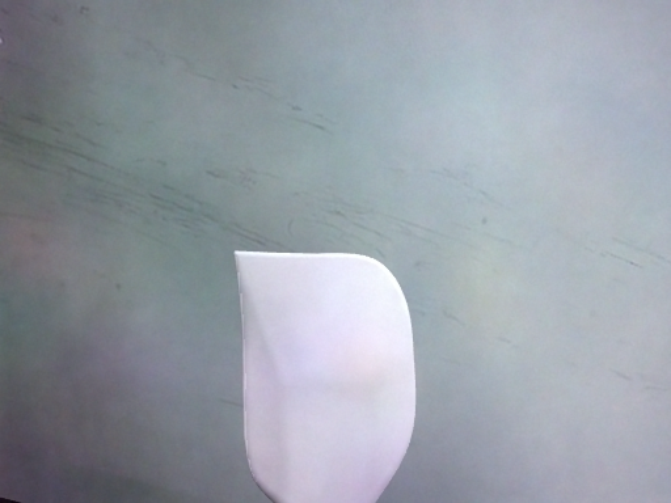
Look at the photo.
Query: Work out how far the spatula at x=333, y=337 is from the point at x=214, y=409. I need it in cm.
Result: 66.2cm
Query: Of the two, the spatula at x=333, y=337 and the point at x=619, y=442, which one is farther back?
Result: The point at x=619, y=442
Query: the depth at the point at x=391, y=299 in cm?
Result: 15.8cm
Query: Camera-to-point at x=126, y=199 range in cm?
Result: 69.8cm
